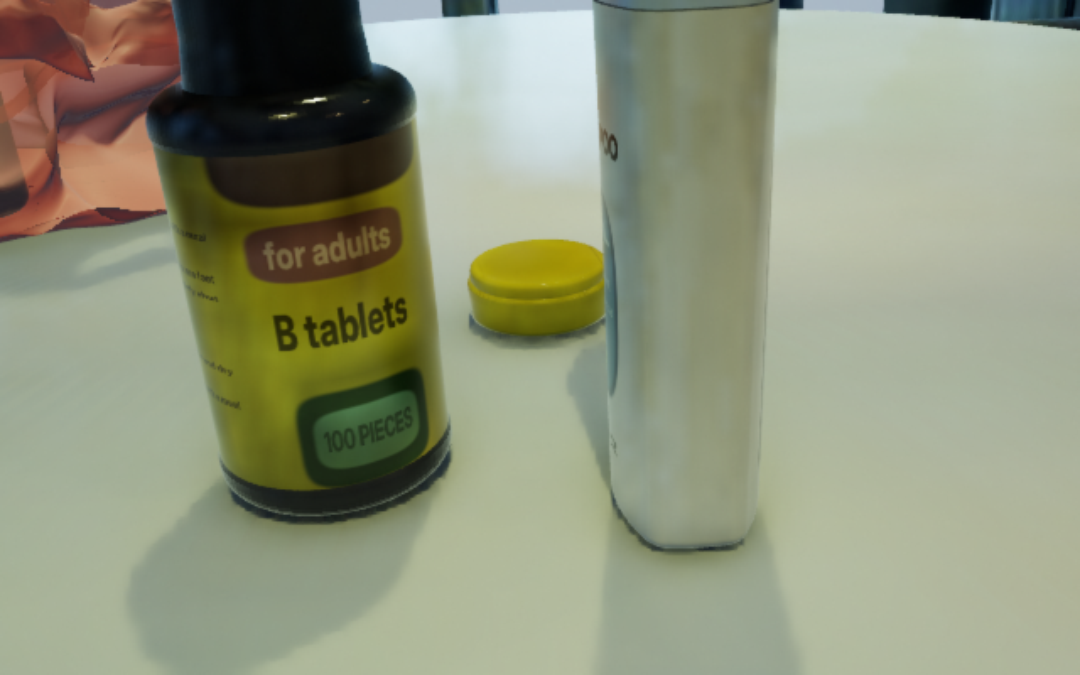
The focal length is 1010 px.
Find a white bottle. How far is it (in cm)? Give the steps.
Location: (704, 336)
Edges: (604, 274), (769, 274)
Span in the image = 769 - 604 = 165 px
Actual span: about 2.9 cm
Depth = focal length * actual span / span in the image = 1010 * 2.9 / 165 = 17.8 cm
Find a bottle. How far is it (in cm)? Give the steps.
Location: (353, 343)
Edges: (179, 265), (428, 238)
Span in the image = sqrt((428 - 179)^2 + (265 - 238)^2) = 250 px
Actual span: about 4.7 cm
Depth = focal length * actual span / span in the image = 1010 * 4.7 / 250 = 19.0 cm
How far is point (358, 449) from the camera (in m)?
0.197
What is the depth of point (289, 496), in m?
0.200
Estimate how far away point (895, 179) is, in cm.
39.5
